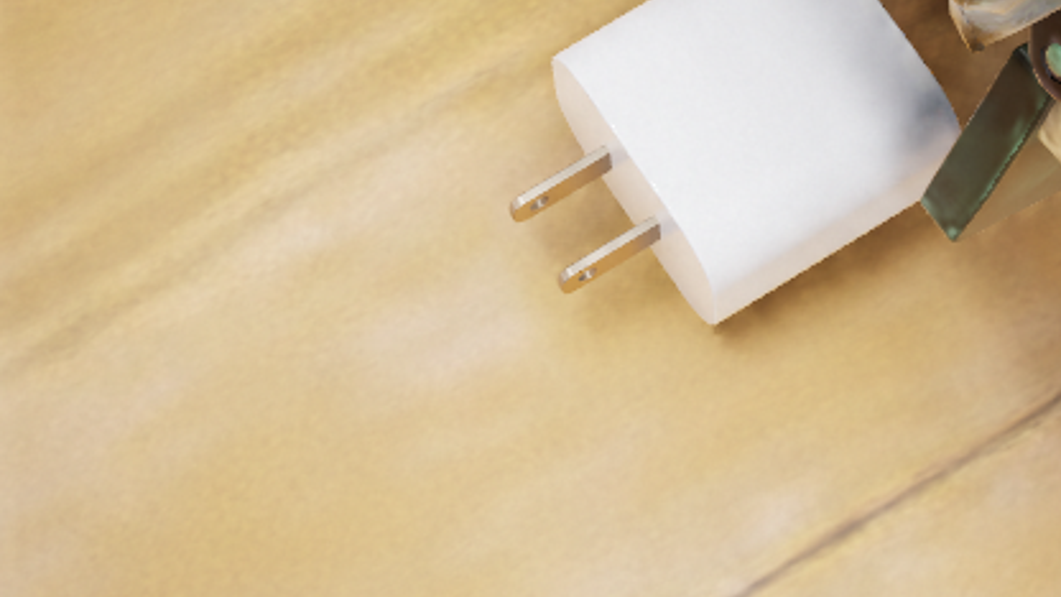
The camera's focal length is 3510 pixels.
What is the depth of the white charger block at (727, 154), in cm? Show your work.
Actual size ≈ 4.3 cm
Opposite edges: (637, 6), (799, 272)
Size in the image = sqrt((799 - 637)^2 + (272 - 6)^2) = 311 px
Distance from the camera = focal length * actual size / size in the image = 3510 * 4.3 / 311 = 48.5 cm
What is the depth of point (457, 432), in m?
0.494
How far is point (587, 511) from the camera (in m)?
0.491
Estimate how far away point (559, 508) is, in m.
0.491
